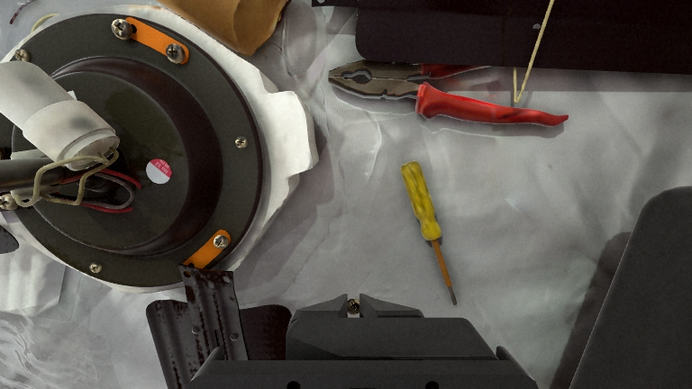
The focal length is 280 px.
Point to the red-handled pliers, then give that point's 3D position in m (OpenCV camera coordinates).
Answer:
(389, 81), at (0.036, -0.092, 0.230)

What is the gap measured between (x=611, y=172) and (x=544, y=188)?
0.06 metres

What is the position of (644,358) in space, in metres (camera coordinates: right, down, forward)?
(0.194, 0.107, 0.182)

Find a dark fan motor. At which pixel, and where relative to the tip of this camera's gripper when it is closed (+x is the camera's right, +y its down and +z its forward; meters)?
(142, 111), offset (-0.127, -0.122, -0.017)

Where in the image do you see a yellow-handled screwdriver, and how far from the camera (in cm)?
[421, 209], 24.9 cm

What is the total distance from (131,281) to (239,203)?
0.346 ft

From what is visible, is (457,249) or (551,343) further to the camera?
(551,343)

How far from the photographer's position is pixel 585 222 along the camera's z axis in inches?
10.53

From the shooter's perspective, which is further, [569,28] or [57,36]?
[569,28]

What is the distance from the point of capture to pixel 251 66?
0.627 feet

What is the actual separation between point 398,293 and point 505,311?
0.11 metres

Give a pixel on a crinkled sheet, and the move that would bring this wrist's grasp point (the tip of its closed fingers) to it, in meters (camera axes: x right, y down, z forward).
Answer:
(372, 203), offset (0.019, -0.063, 0.070)

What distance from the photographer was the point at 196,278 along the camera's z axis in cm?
20.4

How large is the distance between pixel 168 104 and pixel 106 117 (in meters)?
0.04

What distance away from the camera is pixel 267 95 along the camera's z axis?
0.19 m

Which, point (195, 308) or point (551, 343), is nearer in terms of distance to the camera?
point (195, 308)

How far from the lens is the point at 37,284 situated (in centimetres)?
25.9

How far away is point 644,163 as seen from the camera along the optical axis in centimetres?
25.6

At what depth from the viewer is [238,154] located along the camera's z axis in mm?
192

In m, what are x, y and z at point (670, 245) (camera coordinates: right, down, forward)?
(0.207, 0.032, 0.179)

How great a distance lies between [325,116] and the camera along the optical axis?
0.825 ft
